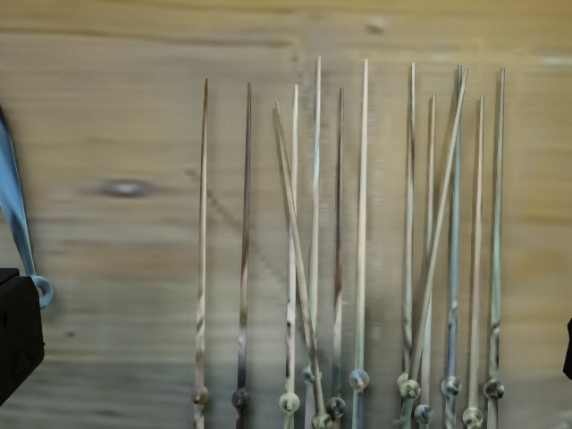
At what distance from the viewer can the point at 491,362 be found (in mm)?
130

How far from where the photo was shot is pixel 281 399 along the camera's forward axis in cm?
13.1

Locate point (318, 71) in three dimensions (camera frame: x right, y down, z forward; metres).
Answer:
(0.010, -0.043, 0.130)

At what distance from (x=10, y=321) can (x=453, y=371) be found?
0.12 meters

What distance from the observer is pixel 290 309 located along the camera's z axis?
13.1cm

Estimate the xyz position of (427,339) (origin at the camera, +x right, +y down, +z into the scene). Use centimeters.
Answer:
(4.2, 3.7, 13.0)

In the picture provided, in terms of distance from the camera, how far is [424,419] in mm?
130

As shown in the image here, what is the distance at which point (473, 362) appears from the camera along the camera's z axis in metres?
0.13

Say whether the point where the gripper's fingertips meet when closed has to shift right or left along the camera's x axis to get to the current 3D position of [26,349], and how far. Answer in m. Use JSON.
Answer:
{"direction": "left", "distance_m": 0.042}

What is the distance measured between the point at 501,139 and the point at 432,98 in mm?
24

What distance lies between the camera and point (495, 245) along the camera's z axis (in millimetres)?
129

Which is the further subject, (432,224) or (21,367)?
(432,224)

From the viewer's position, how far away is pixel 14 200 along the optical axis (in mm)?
132

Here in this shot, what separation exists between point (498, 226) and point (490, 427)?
0.198 ft

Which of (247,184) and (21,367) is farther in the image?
(247,184)

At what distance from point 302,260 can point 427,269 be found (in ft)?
0.12

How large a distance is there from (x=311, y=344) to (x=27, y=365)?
81mm

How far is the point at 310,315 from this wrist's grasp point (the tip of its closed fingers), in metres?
0.06

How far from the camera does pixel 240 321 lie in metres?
0.13

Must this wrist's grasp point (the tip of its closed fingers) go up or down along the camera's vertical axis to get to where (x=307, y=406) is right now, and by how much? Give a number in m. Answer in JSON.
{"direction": "down", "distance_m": 0.041}

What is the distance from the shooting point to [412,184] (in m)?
0.13

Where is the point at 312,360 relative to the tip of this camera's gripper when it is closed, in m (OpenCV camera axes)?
(0.004, 0.027, 0.061)

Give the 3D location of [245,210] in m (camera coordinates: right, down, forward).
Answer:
(-0.012, -0.001, 0.131)

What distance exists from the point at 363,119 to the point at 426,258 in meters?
0.05

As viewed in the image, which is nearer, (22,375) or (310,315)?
(22,375)
